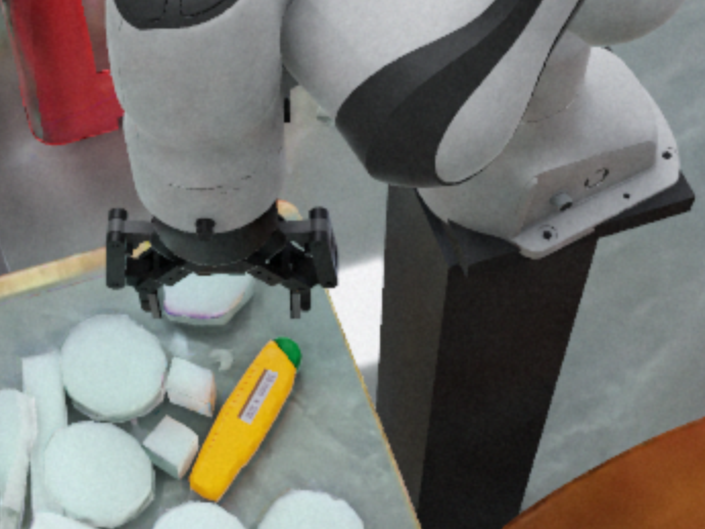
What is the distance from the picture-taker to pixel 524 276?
1282 mm

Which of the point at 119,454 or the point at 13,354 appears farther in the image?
the point at 13,354

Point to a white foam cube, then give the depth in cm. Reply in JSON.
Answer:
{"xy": [170, 440], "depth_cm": 110.7}

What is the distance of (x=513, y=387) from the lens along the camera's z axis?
148.2cm

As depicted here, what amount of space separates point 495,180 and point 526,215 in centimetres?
5.0

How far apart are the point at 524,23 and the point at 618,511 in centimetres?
84.2

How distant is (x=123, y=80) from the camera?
72.1 cm

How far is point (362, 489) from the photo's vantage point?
1.116 m

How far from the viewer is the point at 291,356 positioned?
45.41 inches

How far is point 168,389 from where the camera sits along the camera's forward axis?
1126 millimetres

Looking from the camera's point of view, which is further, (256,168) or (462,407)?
(462,407)

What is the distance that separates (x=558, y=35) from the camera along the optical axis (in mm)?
730

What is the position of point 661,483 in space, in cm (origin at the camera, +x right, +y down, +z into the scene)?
(30.3, 21.5, 145.9)

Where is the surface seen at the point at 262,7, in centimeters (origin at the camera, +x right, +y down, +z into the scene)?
(-4.3, -12.3, 69.7)

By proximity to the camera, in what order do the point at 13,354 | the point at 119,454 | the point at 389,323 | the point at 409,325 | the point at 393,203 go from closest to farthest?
the point at 119,454
the point at 13,354
the point at 393,203
the point at 409,325
the point at 389,323

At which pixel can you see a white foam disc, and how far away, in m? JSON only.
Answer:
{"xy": [107, 387], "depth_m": 1.131}

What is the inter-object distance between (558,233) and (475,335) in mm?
179

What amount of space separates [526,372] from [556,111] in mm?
422

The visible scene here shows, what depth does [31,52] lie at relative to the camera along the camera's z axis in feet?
6.670
